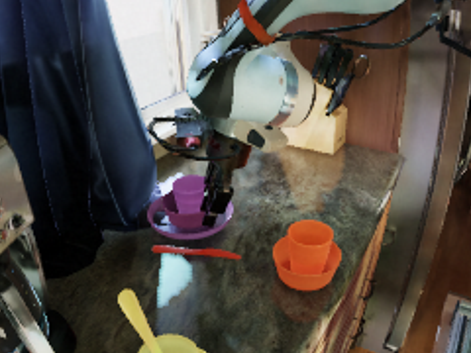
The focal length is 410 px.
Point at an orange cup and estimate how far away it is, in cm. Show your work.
Pixel: (316, 234)
Endpoints: (288, 247), (329, 247)
Span in the image = 329 − 288 = 41 px
Real span ≈ 6.6 cm
Distance from the camera = focal length × real span / span in the image = 410 × 6.6 / 41 = 66.0 cm
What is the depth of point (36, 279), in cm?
58.0
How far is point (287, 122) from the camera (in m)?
0.545
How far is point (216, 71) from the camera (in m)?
0.473
